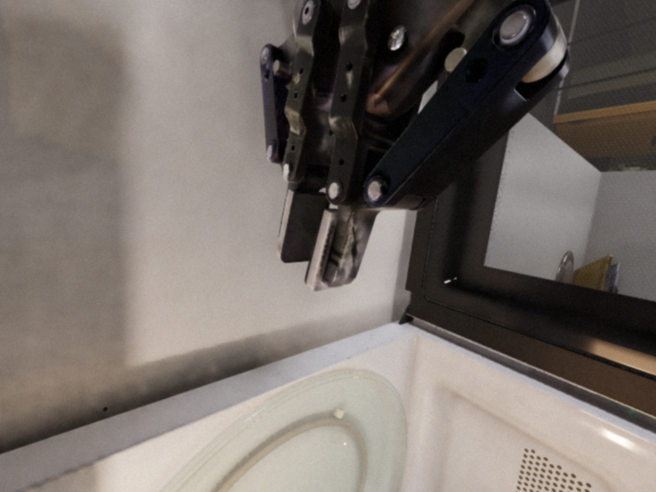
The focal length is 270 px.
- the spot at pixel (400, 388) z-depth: 27.5 cm
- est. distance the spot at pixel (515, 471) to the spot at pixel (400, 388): 10.3 cm
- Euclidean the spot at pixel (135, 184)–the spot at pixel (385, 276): 23.1 cm
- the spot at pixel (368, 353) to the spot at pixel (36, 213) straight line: 22.4 cm
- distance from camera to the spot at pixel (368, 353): 23.2 cm
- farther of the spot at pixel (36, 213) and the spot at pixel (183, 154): the spot at pixel (183, 154)
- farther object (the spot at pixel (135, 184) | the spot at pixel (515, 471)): the spot at pixel (515, 471)
